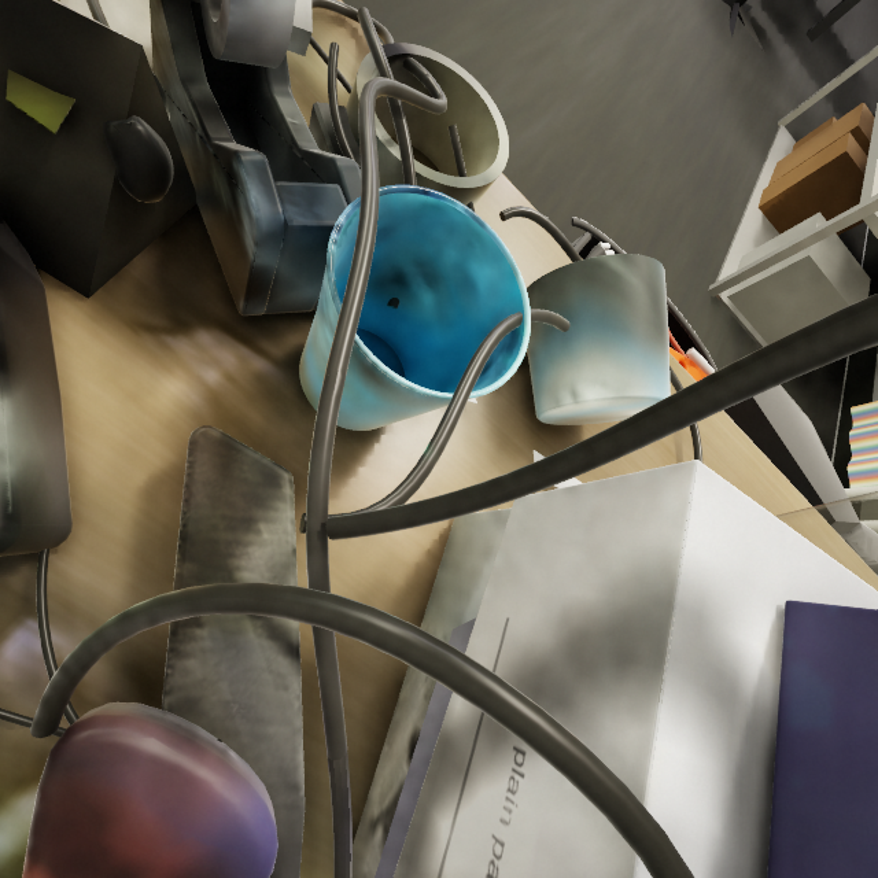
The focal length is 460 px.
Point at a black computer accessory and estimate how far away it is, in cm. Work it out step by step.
Pixel: (150, 152)
Edges: (115, 167), (168, 148)
Apparent size = sqrt((168 - 115)^2 + (167 - 148)^2) = 56 px
Real size ≈ 2.0 cm
Depth = focal length * real size / apparent size = 460 * 2.0 / 56 = 16.4 cm
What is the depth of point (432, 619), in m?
0.212
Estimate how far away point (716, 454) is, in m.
0.358
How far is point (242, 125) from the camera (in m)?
0.223
